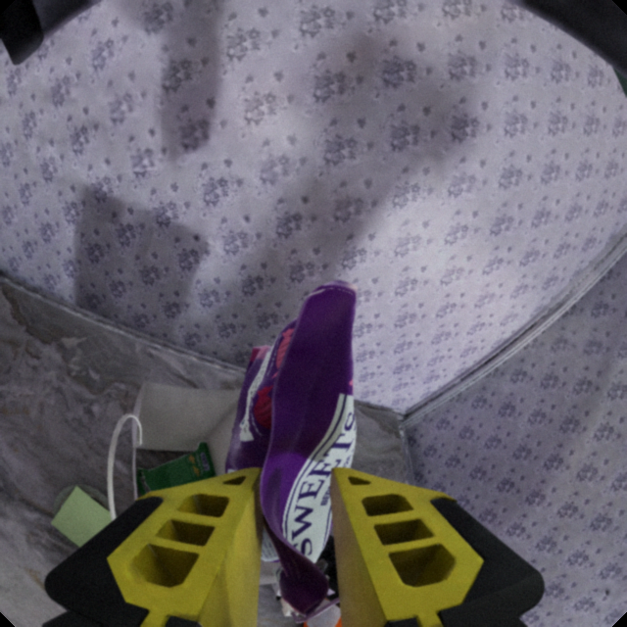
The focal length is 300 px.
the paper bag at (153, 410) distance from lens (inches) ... 12.0
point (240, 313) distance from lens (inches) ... 21.1
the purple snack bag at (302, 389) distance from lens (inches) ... 3.0
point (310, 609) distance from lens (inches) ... 2.2
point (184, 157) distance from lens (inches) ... 13.0
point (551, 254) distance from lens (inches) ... 17.7
